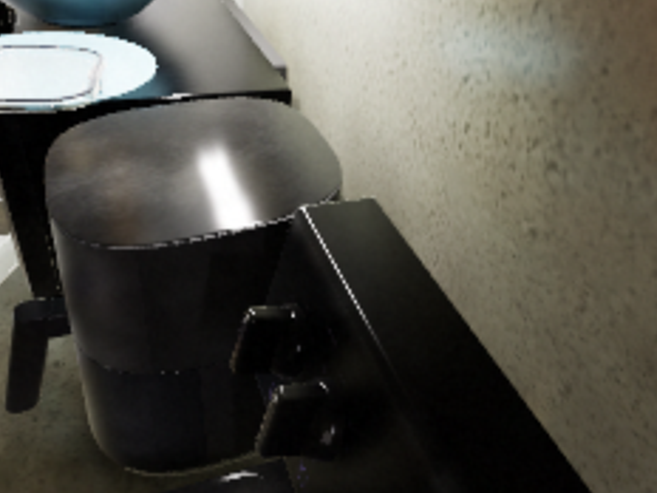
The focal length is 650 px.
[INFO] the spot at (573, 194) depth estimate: 38.7cm
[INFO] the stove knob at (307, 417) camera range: 38.8cm
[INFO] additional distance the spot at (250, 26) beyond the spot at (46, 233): 22.6cm
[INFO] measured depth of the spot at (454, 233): 55.0cm
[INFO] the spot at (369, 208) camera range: 48.0cm
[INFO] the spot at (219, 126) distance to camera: 67.8cm
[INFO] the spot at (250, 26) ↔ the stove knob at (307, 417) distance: 81.2cm
